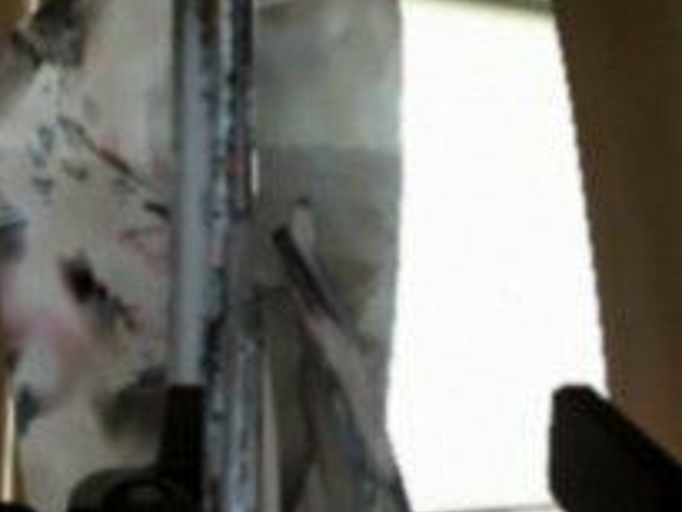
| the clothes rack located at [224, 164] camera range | 23.5 centimetres |
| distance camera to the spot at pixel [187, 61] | 23.8 centimetres |
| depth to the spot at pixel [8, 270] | 25.1 centimetres |
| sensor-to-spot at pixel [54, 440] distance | 24.9 centimetres |
